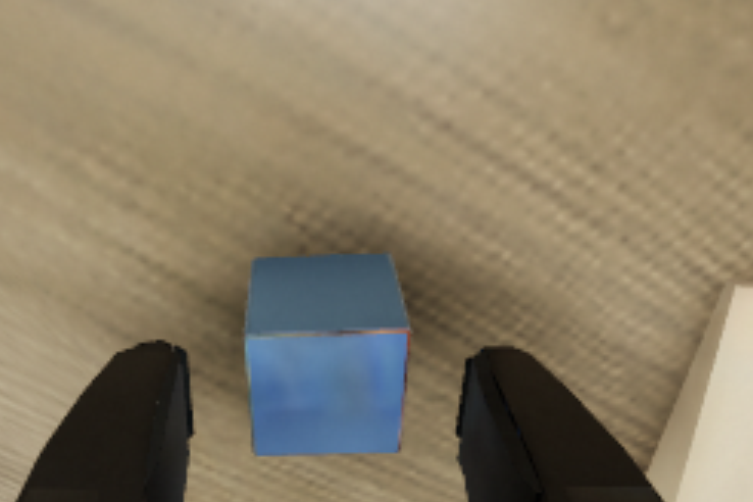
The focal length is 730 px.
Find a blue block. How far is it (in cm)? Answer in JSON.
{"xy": [332, 319], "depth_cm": 13.2}
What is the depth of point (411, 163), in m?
0.145
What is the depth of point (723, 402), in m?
0.162
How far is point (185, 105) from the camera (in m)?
0.139
